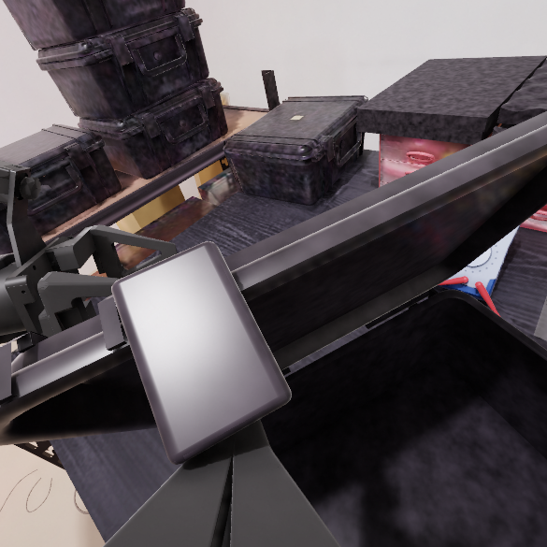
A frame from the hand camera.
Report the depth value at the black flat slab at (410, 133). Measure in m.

Its depth is about 0.473 meters.

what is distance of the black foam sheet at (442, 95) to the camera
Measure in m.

0.473 meters, roughly.

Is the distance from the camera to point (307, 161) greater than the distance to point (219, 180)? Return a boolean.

False

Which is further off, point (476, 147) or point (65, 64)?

That would be point (65, 64).

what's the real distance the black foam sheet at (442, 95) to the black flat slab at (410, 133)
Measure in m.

Close to 0.073 meters.

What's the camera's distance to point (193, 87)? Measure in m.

It's about 0.691 meters away.

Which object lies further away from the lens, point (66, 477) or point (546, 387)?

Point (66, 477) is more distant.

